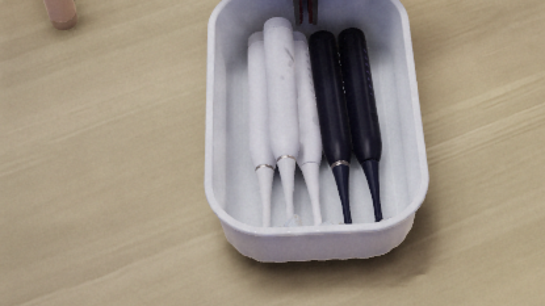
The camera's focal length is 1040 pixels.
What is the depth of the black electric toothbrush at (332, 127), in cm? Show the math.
Actual span ~ 2.3 cm
Edges: (320, 129), (349, 125)
Span in pixels = sqrt((349 - 320)**2 + (129 - 125)**2) = 29 px
Distance = focal length * actual span / span in pixels = 1040 * 2.3 / 29 = 82.5 cm
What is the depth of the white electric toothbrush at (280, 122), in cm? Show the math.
Actual span ~ 2.4 cm
Edges: (268, 123), (299, 121)
Span in pixels = sqrt((299 - 268)**2 + (123 - 121)**2) = 31 px
Distance = focal length * actual span / span in pixels = 1040 * 2.4 / 31 = 80.5 cm
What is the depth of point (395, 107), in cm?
85.4
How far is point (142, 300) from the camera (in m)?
0.77
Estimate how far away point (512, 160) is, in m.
0.84
